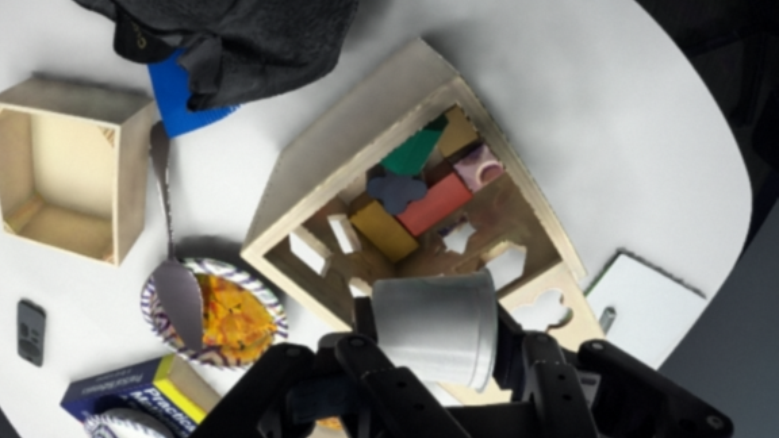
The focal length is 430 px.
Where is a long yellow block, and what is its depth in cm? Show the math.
Pixel: (371, 215)
Opposite edges: (354, 198), (409, 253)
Apparent size = sqrt((409 - 354)^2 + (253 - 198)^2) = 78 px
Real size: about 6.3 cm
Depth = focal length * real size / apparent size = 430 * 6.3 / 78 = 34.7 cm
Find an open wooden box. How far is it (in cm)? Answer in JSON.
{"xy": [102, 141], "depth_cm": 30.8}
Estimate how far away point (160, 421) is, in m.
0.511
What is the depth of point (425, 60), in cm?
20.3
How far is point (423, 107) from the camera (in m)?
0.164
